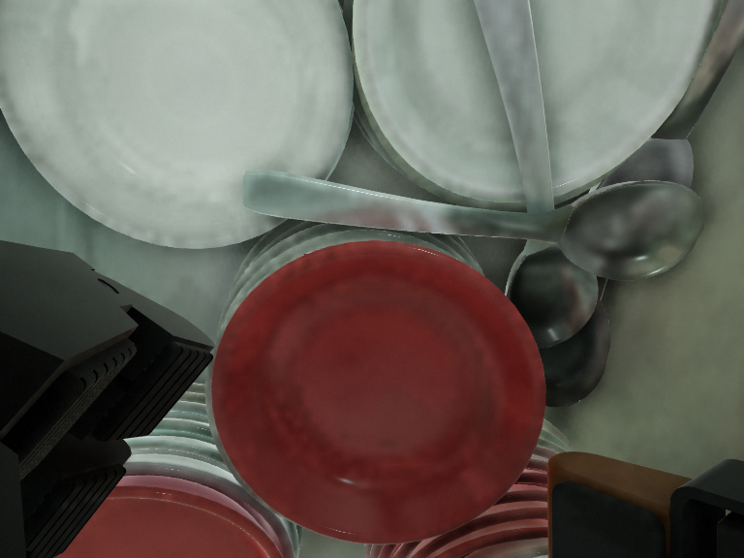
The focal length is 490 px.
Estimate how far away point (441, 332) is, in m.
0.148
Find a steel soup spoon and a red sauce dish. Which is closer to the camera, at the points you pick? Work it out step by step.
Steel soup spoon: pixel (502, 22), depth ≈ 11.5 cm
Red sauce dish: pixel (310, 403), depth ≈ 15.6 cm
Depths: 11.5 < 15.6
Closer to the camera: steel soup spoon
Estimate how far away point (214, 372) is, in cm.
13.7
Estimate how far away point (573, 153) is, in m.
0.148
